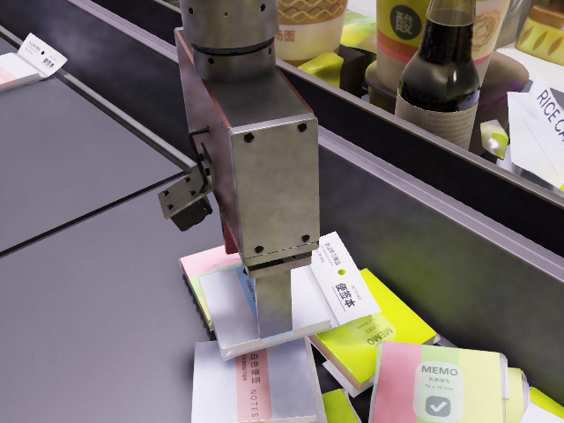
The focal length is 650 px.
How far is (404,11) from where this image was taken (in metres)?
0.573

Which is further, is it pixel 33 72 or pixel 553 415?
pixel 33 72

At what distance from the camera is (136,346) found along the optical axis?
0.475 metres

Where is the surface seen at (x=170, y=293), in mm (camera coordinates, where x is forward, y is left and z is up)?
(519, 88, -65)

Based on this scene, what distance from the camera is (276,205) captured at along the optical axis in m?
0.337

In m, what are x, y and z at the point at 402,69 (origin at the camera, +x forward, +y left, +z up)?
(0.610, -0.113, 0.134)

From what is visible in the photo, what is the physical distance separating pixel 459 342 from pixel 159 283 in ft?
0.781

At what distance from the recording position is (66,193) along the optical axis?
62.4 centimetres

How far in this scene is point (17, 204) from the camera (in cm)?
61.1

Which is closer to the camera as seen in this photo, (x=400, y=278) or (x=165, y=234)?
(x=400, y=278)

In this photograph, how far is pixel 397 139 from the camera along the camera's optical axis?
535mm

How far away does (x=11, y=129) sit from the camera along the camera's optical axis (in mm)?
717

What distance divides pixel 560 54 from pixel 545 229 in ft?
4.487

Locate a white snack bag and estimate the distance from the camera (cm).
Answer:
[541,136], 53.0 cm

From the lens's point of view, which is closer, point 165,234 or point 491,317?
point 491,317

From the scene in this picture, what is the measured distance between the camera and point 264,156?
0.318 metres

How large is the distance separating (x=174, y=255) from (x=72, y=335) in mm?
109

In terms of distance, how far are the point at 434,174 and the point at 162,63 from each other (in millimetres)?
294
